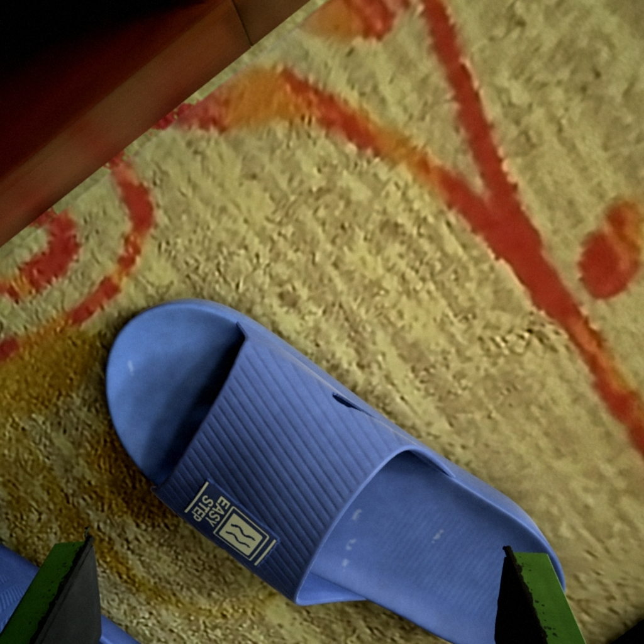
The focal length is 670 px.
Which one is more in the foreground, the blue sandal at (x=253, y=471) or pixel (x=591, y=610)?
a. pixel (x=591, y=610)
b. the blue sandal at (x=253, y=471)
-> b.
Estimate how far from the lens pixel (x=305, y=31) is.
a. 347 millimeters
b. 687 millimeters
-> a.
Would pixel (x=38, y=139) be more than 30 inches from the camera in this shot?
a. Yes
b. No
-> b.
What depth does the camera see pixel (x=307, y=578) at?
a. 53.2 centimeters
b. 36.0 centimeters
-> b.
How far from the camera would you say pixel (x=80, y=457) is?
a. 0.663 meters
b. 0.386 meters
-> b.
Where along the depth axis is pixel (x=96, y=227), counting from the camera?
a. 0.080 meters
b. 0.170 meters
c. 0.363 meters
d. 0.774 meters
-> c.
